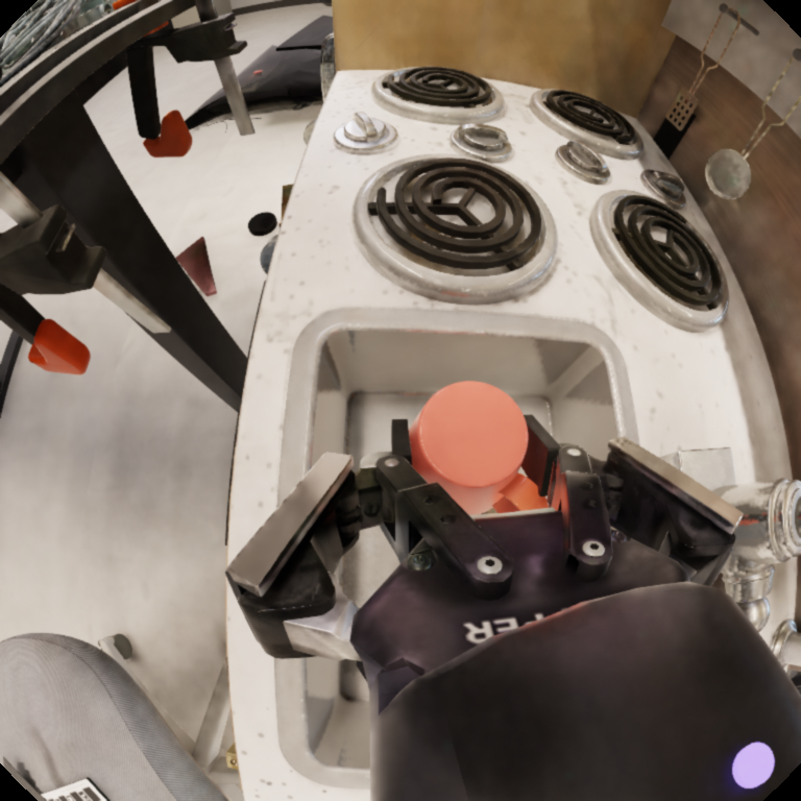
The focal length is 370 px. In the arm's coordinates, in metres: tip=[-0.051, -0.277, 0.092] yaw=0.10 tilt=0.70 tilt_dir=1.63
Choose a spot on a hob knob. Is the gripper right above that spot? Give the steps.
Hob knob: at (582, 158)
Going straight down, the gripper lands at: (440, 458)
Offset right in the image ~ 0.133 m
Offset up in the image ~ 0.227 m
Image right, in the arm's axes = (cos(yaw), sin(yaw)) = (cos(0.10), sin(0.10)) = (0.995, 0.100)
Image up, in the arm's axes = (-sin(yaw), cos(yaw)) = (-0.100, 0.995)
Move = offset right * image right + offset up * image up = 0.133 * (0.995, 0.100) + 0.227 * (-0.100, 0.995) = (0.110, 0.239) m
Goal = tip + move = (-0.051, -0.277) + (0.110, 0.239) = (0.059, -0.038) m
Distance to move = sqrt(0.110**2 + 0.239**2) = 0.263 m
Lined up (within 0.02 m)? 0.263 >= 0.02, so no
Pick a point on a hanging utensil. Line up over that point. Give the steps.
Hanging utensil: at (722, 172)
Going straight down, the gripper lands at: (440, 458)
Offset right in the image ~ 0.227 m
Offset up in the image ~ 0.175 m
Image right, in the arm's axes = (cos(yaw), sin(yaw)) = (cos(0.10), sin(0.10)) = (0.995, 0.100)
Image up, in the arm's axes = (-sin(yaw), cos(yaw)) = (-0.100, 0.995)
Move = offset right * image right + offset up * image up = 0.227 * (0.995, 0.100) + 0.175 * (-0.100, 0.995) = (0.208, 0.197) m
Goal = tip + move = (-0.051, -0.277) + (0.208, 0.197) = (0.157, -0.080) m
Distance to move = sqrt(0.208**2 + 0.197**2) = 0.286 m
Lined up before moving (within 0.02 m)? 0.286 >= 0.02, so no
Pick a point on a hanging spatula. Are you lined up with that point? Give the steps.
Hanging spatula: at (688, 97)
Going straight down, the gripper lands at: (440, 458)
Offset right in the image ~ 0.232 m
Offset up in the image ~ 0.260 m
Image right, in the arm's axes = (cos(yaw), sin(yaw)) = (cos(0.10), sin(0.10)) = (0.995, 0.100)
Image up, in the arm's axes = (-sin(yaw), cos(yaw)) = (-0.100, 0.995)
Move = offset right * image right + offset up * image up = 0.232 * (0.995, 0.100) + 0.260 * (-0.100, 0.995) = (0.205, 0.282) m
Goal = tip + move = (-0.051, -0.277) + (0.205, 0.282) = (0.154, 0.005) m
Distance to move = sqrt(0.205**2 + 0.282**2) = 0.349 m
Lined up (within 0.02 m)? 0.349 >= 0.02, so no
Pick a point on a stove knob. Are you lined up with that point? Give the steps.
Stove knob: at (370, 129)
Going straight down, the gripper lands at: (440, 458)
Offset right in the image ~ -0.045 m
Offset up in the image ~ 0.228 m
Image right, in the arm's axes = (cos(yaw), sin(yaw)) = (cos(0.10), sin(0.10)) = (0.995, 0.100)
Image up, in the arm's axes = (-sin(yaw), cos(yaw)) = (-0.100, 0.995)
Move = offset right * image right + offset up * image up = -0.045 * (0.995, 0.100) + 0.228 * (-0.100, 0.995) = (-0.068, 0.222) m
Goal = tip + move = (-0.051, -0.277) + (-0.068, 0.222) = (-0.119, -0.055) m
Distance to move = sqrt((-0.068)**2 + 0.222**2) = 0.232 m
Lined up (within 0.02 m)? 0.232 >= 0.02, so no
